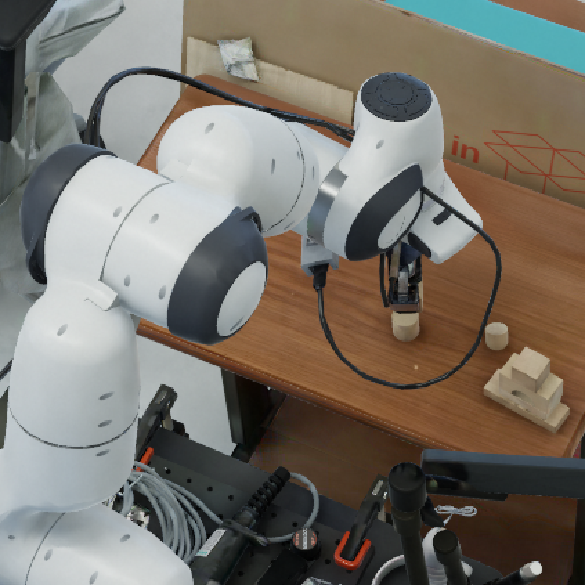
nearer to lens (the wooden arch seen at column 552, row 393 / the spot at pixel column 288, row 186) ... the spot at pixel column 288, row 186
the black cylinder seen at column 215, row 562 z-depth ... 2.6 meters
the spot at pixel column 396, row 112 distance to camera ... 2.4 meters
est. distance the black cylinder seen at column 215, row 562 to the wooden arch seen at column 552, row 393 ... 0.4 meters
